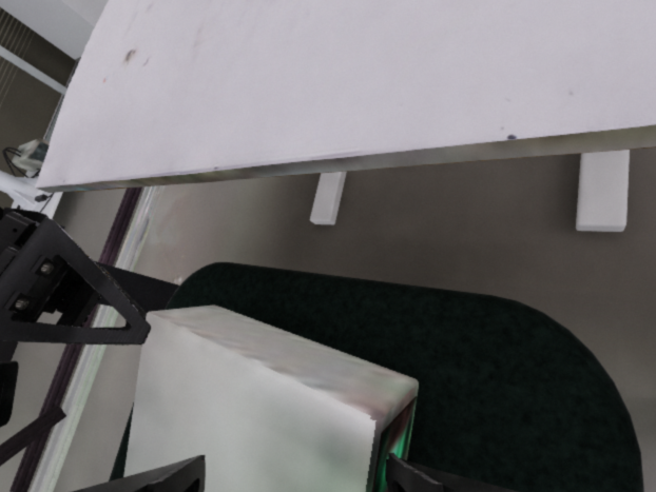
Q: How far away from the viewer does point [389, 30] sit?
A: around 22.4cm
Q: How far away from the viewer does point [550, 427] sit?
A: around 22.3cm
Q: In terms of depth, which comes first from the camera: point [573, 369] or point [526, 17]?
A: point [526, 17]
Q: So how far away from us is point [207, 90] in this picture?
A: around 31.1cm
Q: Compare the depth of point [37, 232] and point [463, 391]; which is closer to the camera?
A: point [37, 232]
